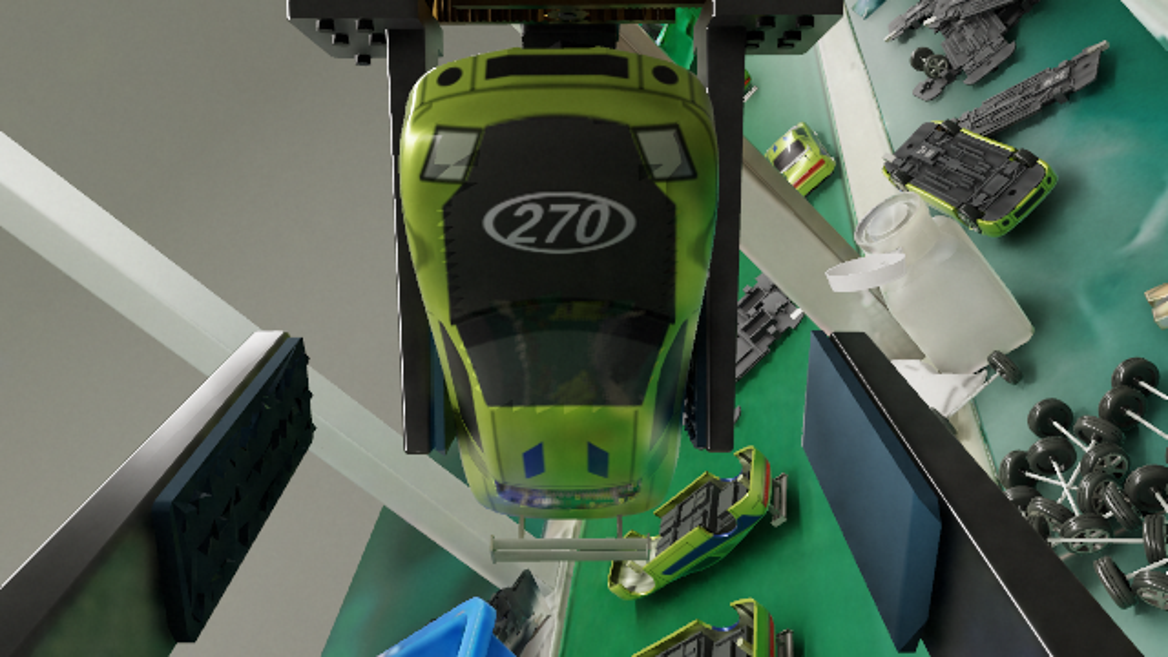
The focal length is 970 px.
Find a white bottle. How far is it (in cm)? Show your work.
Position in the image: (948, 278)
Edge pixels: (908, 333), (992, 270)
Span in the image = √((992 − 908)² + (333 − 270)²) = 105 px
Real span ≈ 5.5 cm
Distance from the camera = focal length × real span ÷ span in the image = 970 × 5.5 ÷ 105 = 50.8 cm
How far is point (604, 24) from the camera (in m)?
0.241
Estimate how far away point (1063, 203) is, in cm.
59.4
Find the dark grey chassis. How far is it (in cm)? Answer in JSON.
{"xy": [964, 50], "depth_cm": 80.8}
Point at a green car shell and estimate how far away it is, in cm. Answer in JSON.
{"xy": [685, 521], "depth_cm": 63.8}
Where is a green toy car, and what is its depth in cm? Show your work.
Position in the image: (568, 349)
Edge pixels: (423, 304), (702, 304)
Span in the image = 702 − 423 = 279 px
Real span ≈ 5.2 cm
Distance from the camera = focal length × real span ÷ span in the image = 970 × 5.2 ÷ 279 = 18.1 cm
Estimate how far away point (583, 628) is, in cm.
70.2
